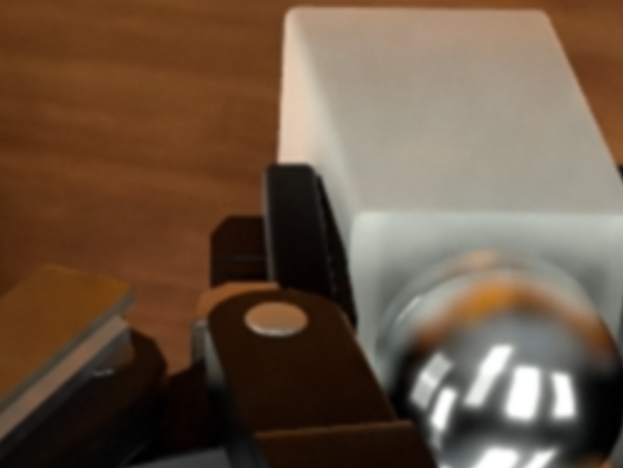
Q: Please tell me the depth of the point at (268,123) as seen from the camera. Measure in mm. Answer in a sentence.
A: In camera coordinates, the point at (268,123) has a depth of 252 mm.
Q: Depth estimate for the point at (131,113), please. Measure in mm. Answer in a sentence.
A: The z-distance from the camera to the point at (131,113) is 249 mm.
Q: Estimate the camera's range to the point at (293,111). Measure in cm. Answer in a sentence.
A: The point at (293,111) is at a depth of 19.3 cm.
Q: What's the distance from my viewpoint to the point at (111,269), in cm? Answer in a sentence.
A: Measured from the camera, the point at (111,269) is 26.2 cm away.
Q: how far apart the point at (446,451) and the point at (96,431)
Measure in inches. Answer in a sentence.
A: The segment joining the point at (446,451) and the point at (96,431) has a length of 1.5 in.
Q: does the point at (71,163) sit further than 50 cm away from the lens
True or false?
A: False.
